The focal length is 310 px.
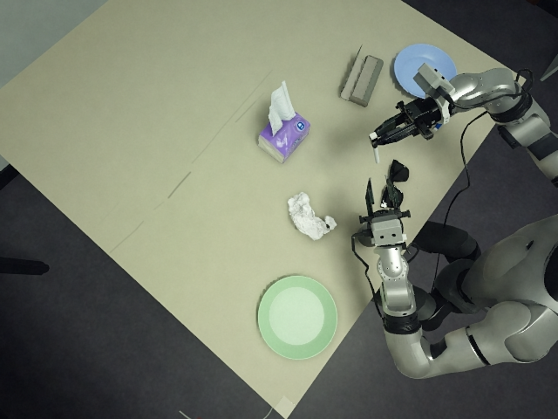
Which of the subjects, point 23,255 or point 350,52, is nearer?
point 350,52

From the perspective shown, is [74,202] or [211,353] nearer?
[74,202]

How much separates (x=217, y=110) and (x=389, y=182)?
529mm

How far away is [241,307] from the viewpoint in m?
0.753

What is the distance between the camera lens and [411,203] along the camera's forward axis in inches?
32.91

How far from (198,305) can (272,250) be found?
0.224 metres

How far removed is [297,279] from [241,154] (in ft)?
1.208

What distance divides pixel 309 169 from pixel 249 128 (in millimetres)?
206

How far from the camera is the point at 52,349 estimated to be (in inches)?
55.69

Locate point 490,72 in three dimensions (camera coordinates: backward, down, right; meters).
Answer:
(-0.524, -0.233, 0.359)

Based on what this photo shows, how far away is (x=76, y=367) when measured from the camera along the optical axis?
1401 mm

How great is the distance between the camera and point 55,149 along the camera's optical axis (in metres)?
0.830

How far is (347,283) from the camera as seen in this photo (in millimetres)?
778

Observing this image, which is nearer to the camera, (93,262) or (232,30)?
(232,30)

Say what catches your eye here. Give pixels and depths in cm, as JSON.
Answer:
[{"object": "purple tissue pack", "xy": [282, 122], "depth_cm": 80.0}, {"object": "green plate", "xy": [289, 313], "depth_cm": 75.1}, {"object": "grey open glasses case", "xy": [357, 97], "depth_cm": 87.3}, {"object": "crumpled white tissue", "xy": [297, 209], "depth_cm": 79.5}]

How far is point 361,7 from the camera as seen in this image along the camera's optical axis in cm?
98.9

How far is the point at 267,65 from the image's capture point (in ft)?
3.025

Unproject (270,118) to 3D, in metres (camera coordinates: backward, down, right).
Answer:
(-0.719, -0.212, -0.019)
